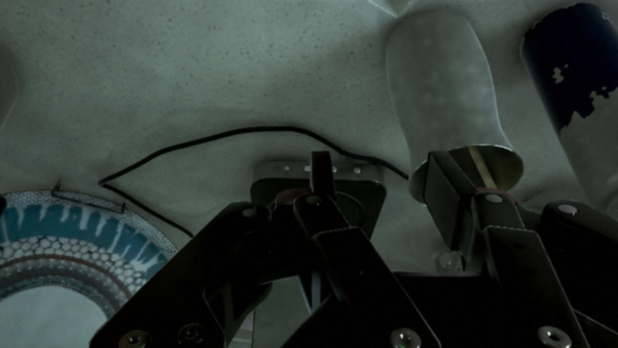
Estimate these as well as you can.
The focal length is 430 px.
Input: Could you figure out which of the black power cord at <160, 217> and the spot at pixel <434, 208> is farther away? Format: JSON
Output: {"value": "black power cord at <160, 217>"}
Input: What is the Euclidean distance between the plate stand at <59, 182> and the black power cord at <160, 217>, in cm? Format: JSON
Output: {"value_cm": 14.1}
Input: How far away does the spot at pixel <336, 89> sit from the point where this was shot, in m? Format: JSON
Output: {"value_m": 0.456}
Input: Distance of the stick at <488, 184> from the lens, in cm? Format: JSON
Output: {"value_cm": 33.2}
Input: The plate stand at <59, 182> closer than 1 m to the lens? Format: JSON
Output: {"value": true}
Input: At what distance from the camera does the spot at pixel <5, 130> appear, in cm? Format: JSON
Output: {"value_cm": 50.5}
